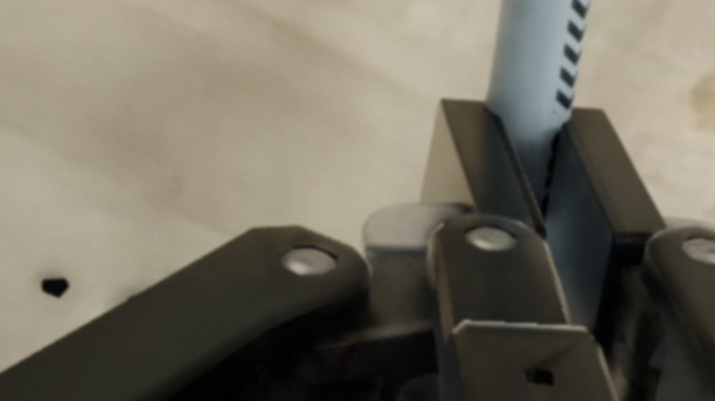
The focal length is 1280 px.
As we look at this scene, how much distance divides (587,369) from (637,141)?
125mm

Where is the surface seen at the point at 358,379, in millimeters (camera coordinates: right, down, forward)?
(0, 17, 122)

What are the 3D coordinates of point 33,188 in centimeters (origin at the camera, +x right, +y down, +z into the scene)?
(-5.5, -0.2, 21.6)

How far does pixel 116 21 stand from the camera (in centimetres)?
20.3

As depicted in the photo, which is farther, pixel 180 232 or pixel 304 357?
pixel 180 232

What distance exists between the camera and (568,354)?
3.93 inches

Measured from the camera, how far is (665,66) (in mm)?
211

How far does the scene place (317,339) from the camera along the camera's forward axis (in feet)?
0.384

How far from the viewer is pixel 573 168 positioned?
153 mm

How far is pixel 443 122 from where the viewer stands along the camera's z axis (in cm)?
16.1

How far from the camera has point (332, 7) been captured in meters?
0.204

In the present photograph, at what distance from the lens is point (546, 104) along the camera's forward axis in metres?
0.158

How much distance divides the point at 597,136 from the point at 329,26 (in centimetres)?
6.2

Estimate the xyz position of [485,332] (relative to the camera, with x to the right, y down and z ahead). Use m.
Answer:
(0.010, 0.011, 0.102)

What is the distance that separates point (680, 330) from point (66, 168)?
4.97 inches

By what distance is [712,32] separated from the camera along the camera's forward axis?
20.8 cm

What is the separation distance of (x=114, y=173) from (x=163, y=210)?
11 mm

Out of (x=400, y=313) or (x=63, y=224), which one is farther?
(x=63, y=224)

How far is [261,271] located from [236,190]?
0.103m

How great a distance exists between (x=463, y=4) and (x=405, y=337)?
96mm
